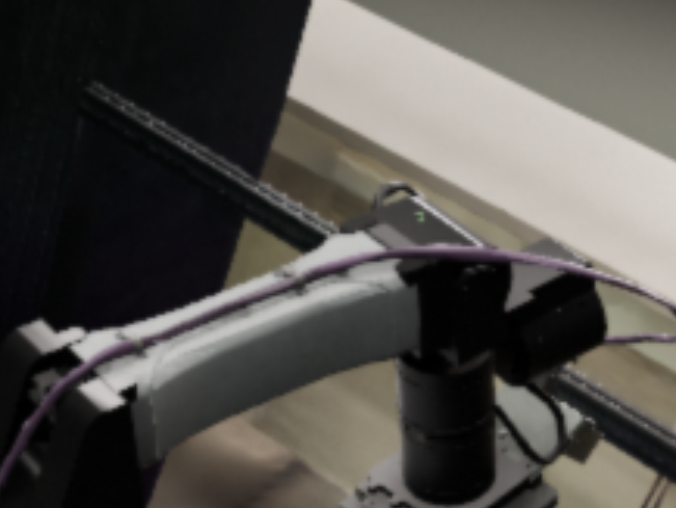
Of point (x=238, y=297) and point (x=45, y=35), which lies nearer to the camera? Answer: point (x=238, y=297)
Depth reading at point (x=490, y=372)? Answer: 111.1 centimetres
What distance is point (x=35, y=465) from the camera at? Answer: 100.0 centimetres
Range to point (x=443, y=344)? Answer: 106.7 centimetres
